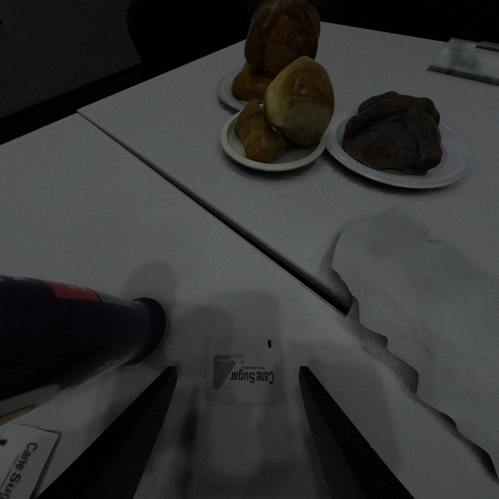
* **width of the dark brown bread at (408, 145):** 114 mm
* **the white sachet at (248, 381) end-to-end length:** 56 mm
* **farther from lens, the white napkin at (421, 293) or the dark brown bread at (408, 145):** The dark brown bread
